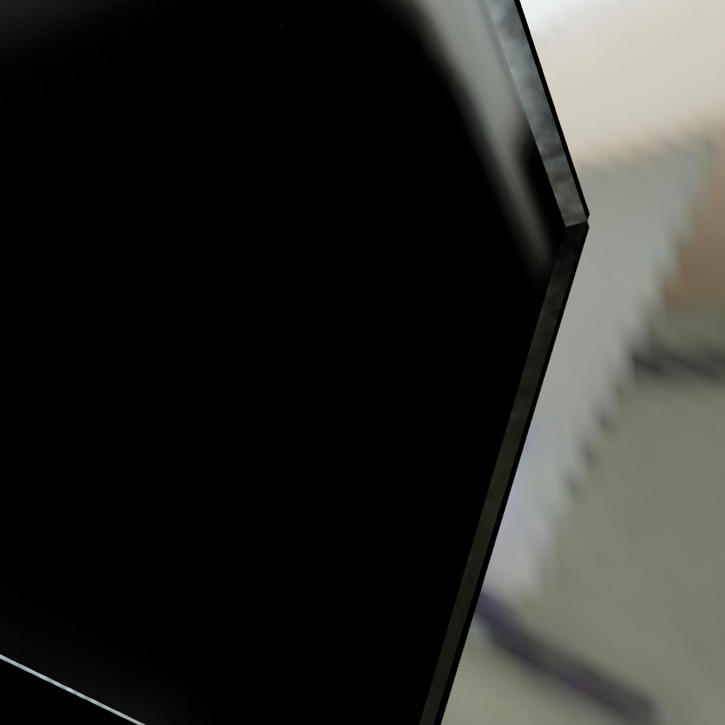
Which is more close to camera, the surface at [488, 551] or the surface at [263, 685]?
Closer: the surface at [263, 685]

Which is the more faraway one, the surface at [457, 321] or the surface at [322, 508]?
The surface at [457, 321].

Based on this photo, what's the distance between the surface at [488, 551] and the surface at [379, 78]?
Straight line: 2.06 meters.

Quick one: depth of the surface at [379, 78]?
Around 2.07 meters.

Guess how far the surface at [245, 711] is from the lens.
It's roughly 1.29 meters from the lens.

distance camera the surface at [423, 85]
The surface at [423, 85] sits about 2.35 meters away.

